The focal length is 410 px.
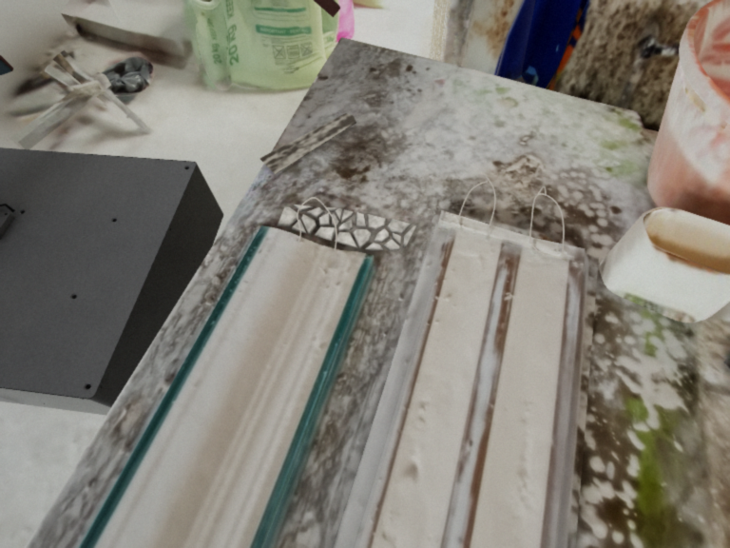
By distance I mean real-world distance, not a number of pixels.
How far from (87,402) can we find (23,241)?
40.0cm

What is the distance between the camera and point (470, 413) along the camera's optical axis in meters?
0.352

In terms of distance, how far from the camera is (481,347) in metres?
0.380

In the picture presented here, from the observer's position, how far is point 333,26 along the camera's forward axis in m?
1.746

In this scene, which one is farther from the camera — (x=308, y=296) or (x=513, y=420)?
(x=308, y=296)

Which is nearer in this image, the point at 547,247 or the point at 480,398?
the point at 480,398

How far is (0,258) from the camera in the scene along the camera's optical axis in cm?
86.0

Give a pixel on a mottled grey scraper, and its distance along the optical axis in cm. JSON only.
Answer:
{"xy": [296, 146], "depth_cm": 53.9}

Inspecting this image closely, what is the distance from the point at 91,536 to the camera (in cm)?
31.6

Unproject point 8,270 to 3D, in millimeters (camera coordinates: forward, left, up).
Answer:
(844, 730, 7)

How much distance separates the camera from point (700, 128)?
1.191ft

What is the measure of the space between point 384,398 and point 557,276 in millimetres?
211

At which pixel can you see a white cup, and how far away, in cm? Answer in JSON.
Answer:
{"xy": [666, 268], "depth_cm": 36.3}

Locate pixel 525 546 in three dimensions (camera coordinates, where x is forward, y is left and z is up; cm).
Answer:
(30.4, -11.8, -20.0)

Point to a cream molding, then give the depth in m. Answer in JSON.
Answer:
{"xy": [420, 481], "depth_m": 0.327}

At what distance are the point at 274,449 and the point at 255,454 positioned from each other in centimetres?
1.8

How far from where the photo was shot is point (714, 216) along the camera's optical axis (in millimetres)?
408

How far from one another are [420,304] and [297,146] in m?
0.273

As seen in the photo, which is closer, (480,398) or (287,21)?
(480,398)

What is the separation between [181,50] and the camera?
1.705 metres
